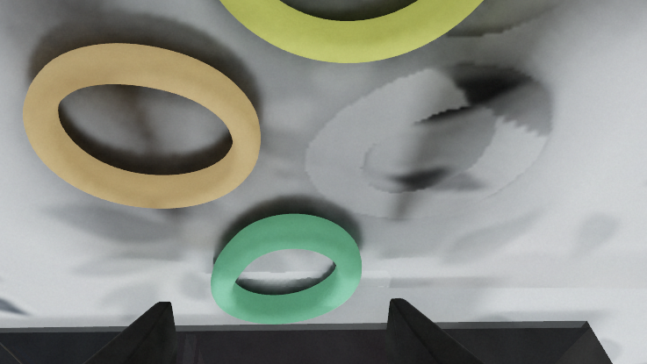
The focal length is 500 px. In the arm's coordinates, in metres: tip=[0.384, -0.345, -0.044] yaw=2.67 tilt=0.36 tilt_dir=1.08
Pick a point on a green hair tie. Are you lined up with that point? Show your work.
Green hair tie: pixel (340, 249)
Spot straight below the gripper: (280, 249)
Offset right in the picture ~ 0.013 m
Offset up in the picture ~ 0.011 m
Picture right, in the arm's axes = (cos(yaw), sin(yaw)) = (cos(2.67), sin(2.67)) = (-0.891, 0.454)
Picture up, in the arm's axes = (-sin(yaw), cos(yaw)) = (-0.454, -0.891)
Move = offset right * picture right + offset up * picture up = 0.013 * (-0.891, 0.454) + 0.011 * (-0.454, -0.891) = (-0.017, -0.004) m
Target = tip + move = (0.384, -0.345) + (-0.017, -0.004) = (0.367, -0.349) m
Distance to move = sqrt((-0.017)**2 + (-0.004)**2) = 0.017 m
Lined up (within 0.02 m)? 0.017 < 0.02, so yes
